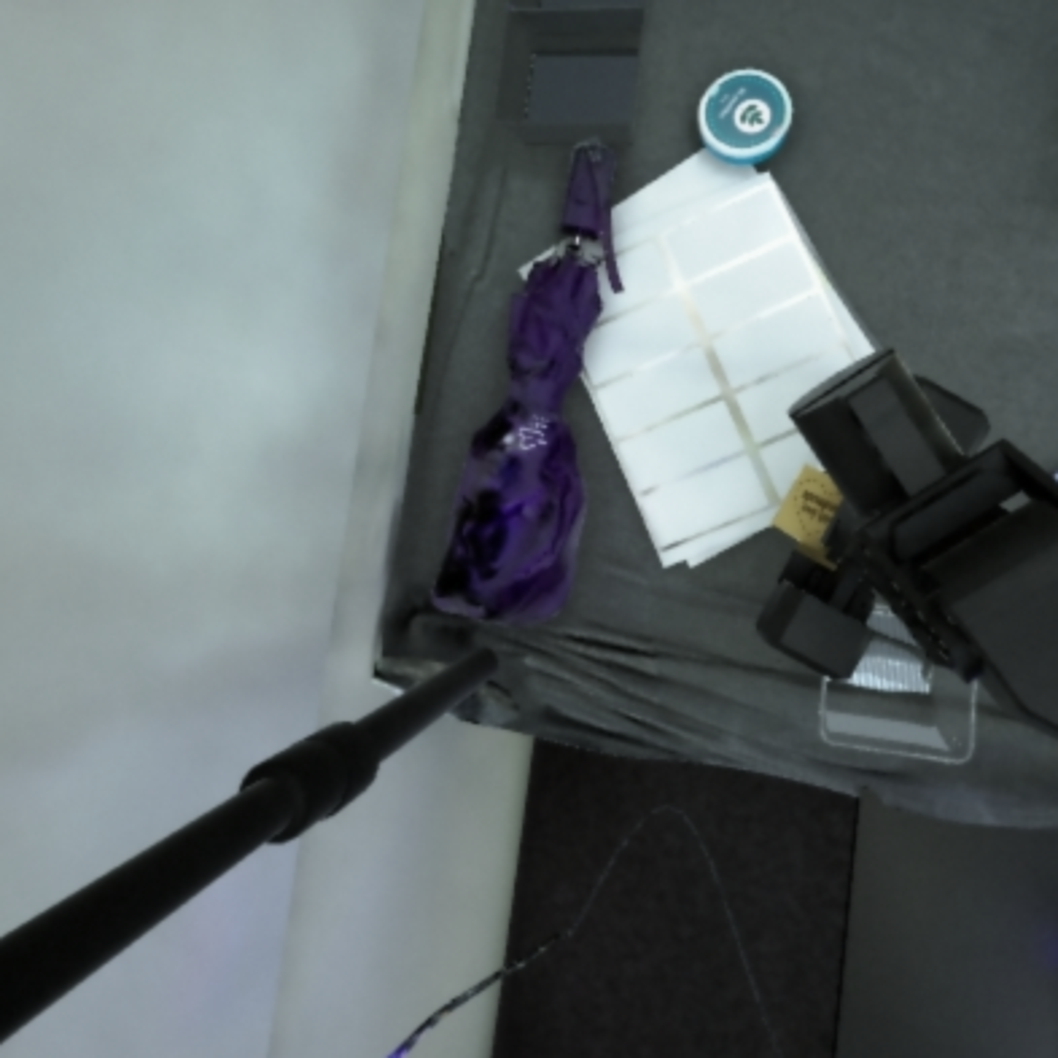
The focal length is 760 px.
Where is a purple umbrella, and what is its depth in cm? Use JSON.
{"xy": [518, 566], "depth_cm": 57.0}
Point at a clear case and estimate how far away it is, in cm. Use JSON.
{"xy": [948, 741], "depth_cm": 53.8}
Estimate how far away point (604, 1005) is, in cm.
130.4
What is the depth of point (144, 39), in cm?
33.5
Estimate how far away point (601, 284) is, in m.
0.668
